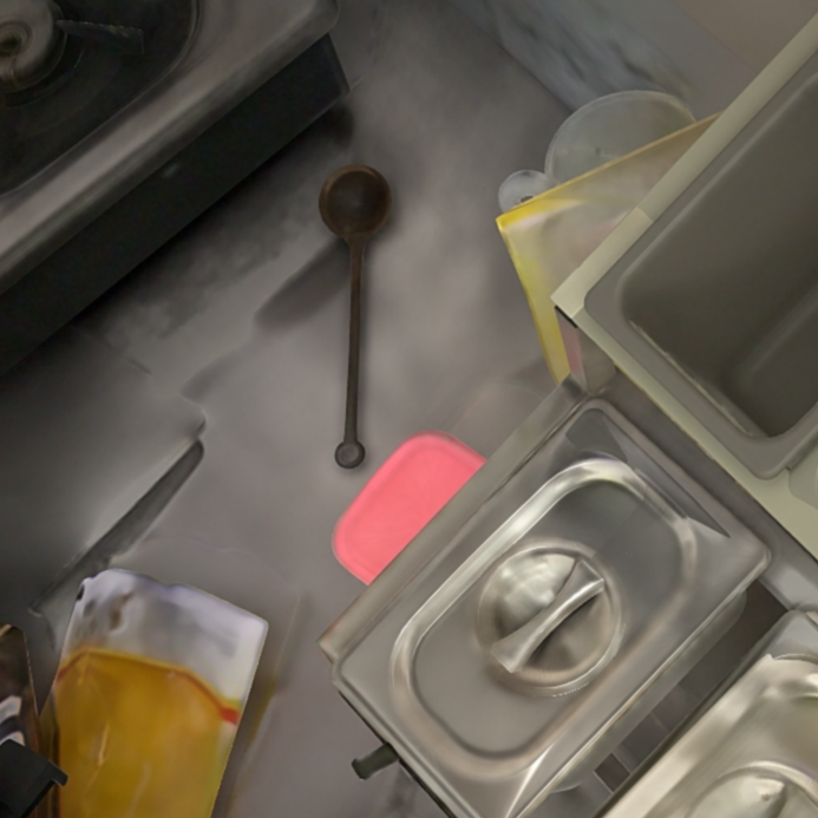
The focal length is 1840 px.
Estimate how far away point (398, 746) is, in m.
0.805
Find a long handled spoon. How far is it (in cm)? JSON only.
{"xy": [365, 191], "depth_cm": 120.6}
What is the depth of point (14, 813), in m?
0.830
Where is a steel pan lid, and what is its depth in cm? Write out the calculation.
Position in the image: (568, 606)
Edge pixels: (405, 765), (685, 471)
Span in the image = sqrt((685 - 405)^2 + (765 - 471)^2) = 406 px
Physical span: about 17.6 cm
Distance = focal length * physical span / span in the image = 1840 * 17.6 / 406 = 79.8 cm
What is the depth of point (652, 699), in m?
0.858
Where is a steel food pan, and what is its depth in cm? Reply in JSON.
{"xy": [589, 426], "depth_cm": 81.7}
